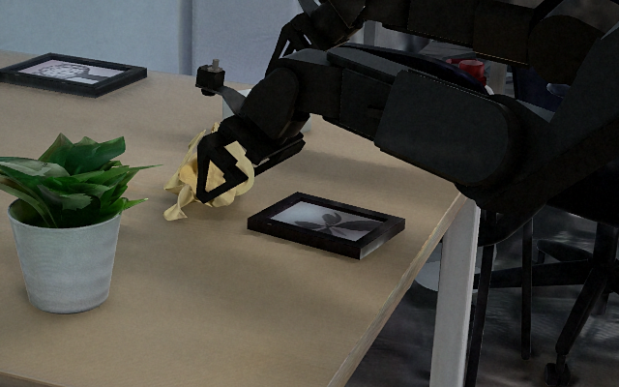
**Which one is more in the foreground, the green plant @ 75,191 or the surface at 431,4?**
green plant @ 75,191

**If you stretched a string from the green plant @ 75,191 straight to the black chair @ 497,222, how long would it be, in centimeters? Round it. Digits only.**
131

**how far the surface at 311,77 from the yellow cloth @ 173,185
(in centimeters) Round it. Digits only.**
26

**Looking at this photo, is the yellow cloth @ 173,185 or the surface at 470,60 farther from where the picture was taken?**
surface at 470,60

